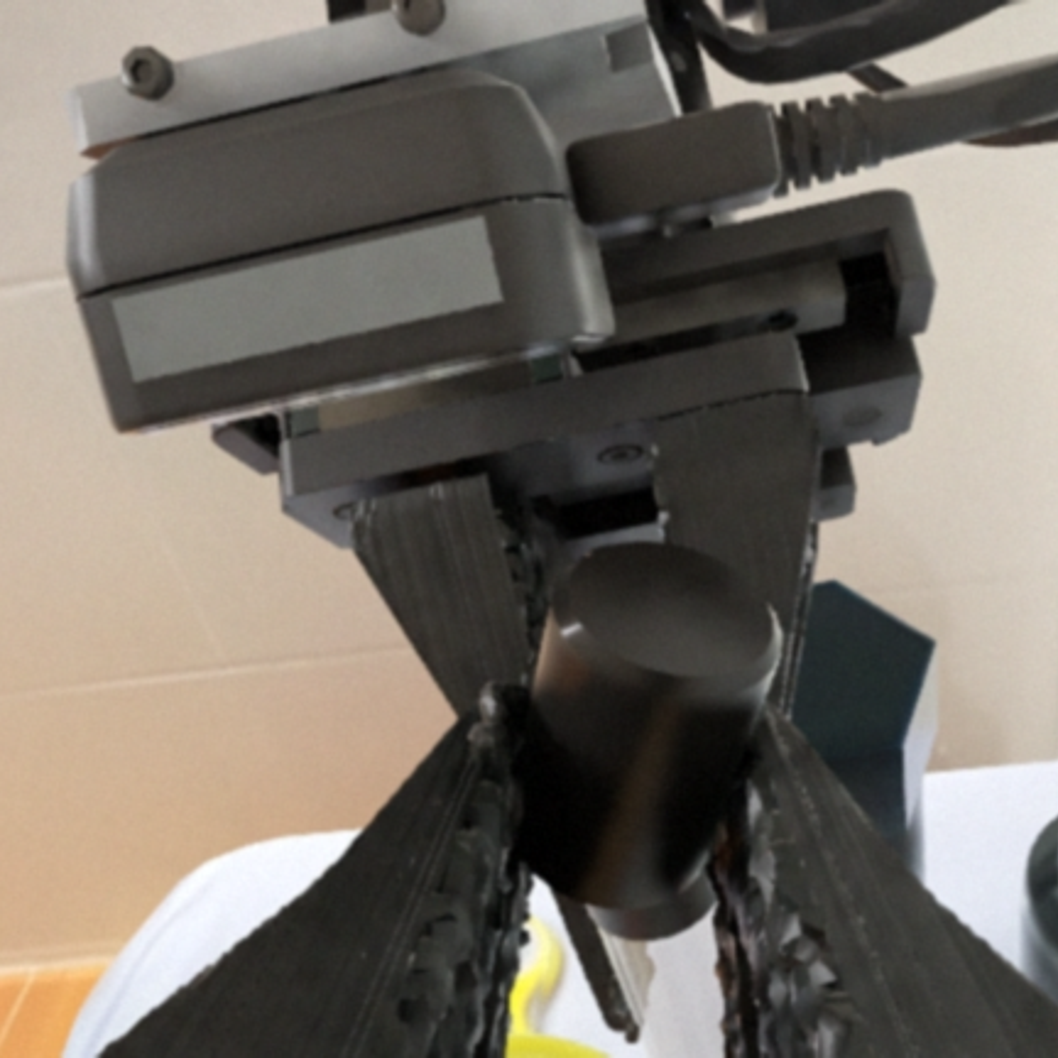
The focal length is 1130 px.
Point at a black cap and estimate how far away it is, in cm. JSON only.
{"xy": [633, 760], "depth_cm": 8.3}
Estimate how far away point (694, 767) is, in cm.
8.4
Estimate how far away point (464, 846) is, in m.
0.071
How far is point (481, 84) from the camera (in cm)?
8.8
